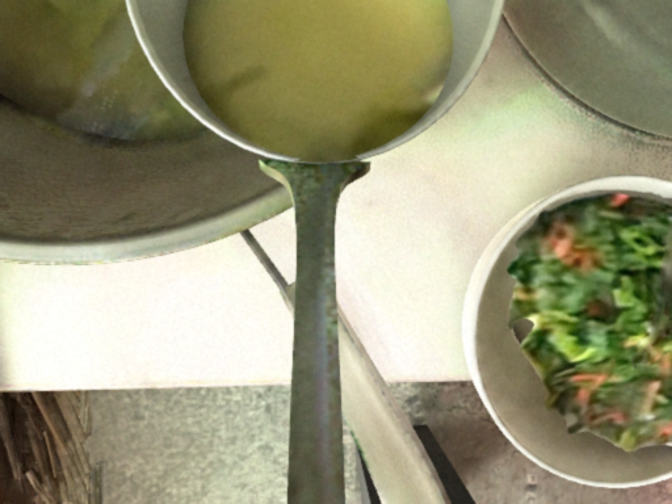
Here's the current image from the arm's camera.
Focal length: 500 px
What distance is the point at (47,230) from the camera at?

~19 centimeters

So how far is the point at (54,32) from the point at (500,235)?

~23 centimeters

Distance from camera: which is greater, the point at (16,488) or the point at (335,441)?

The point at (16,488)

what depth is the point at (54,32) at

~24 centimeters

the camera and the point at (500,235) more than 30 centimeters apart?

No

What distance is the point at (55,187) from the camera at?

~22 centimeters

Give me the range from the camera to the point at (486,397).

~22 centimeters

